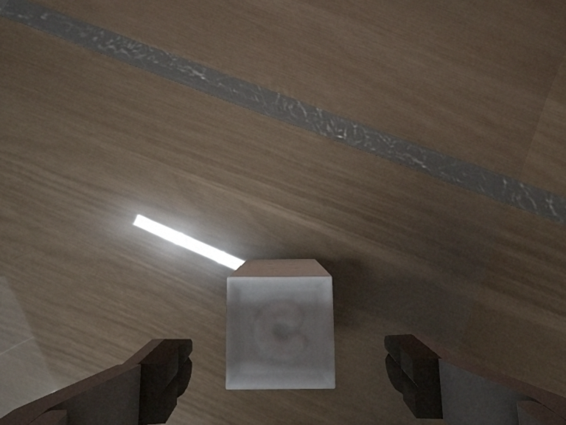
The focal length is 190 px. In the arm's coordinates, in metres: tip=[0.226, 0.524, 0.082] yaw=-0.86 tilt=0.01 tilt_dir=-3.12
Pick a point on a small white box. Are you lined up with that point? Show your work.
Small white box: at (263, 322)
Spot straight below the gripper: (288, 337)
Error right in the image ≈ -0.012 m
Error up in the image ≈ 0.008 m
Image right, in the arm's axes = (cos(yaw), sin(yaw)) = (cos(-0.86), sin(-0.86)) = (0.652, -0.758)
Image up, in the arm's axes = (-sin(yaw), cos(yaw)) = (0.758, 0.652)
Move = error right × image right + error up × image up = -0.012 × (0.652, -0.758) + 0.008 × (0.758, 0.652) = (-0.002, 0.014) m
Goal = tip + move = (0.226, 0.524) + (-0.002, 0.014) = (0.224, 0.538) m
Distance to move = √((-0.002)² + 0.014²) = 0.014 m
Lined up (within 0.02 m)? 0.014 < 0.02, so yes
